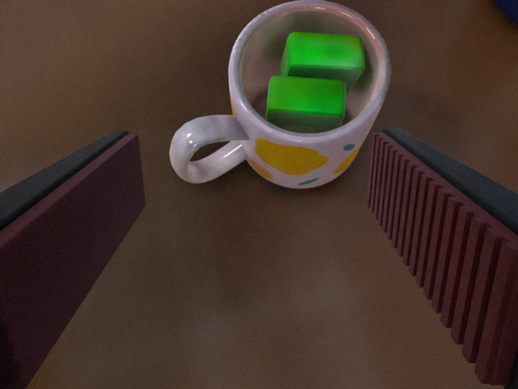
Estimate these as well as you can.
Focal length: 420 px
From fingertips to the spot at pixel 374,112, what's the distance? 14 cm
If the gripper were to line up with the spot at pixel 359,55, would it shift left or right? Right
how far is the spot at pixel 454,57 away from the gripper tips 31 cm
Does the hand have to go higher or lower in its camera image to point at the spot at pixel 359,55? Up
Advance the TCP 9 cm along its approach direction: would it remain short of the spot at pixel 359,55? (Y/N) Y
